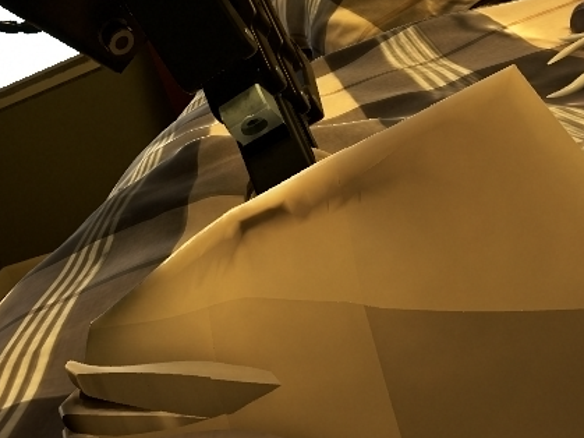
Checking: how far is the spot at column 436, row 53 from my camera right now in inches? Round it.
21 in
Tell me how far it is between the folded cloth near column 527, row 338 and the spot at column 275, row 88. Give it in inches. Round it.
4 in
If I'm looking through this camera, how far away is the folded cloth near column 527, row 338 in inches? Round it.
5 in
From where this photo was taken, how far away is the spot at column 547, row 110 in inches? Round it.
4 in
The spot at column 360, row 152 and the spot at column 220, row 394: distance in inches? Round it.
3 in
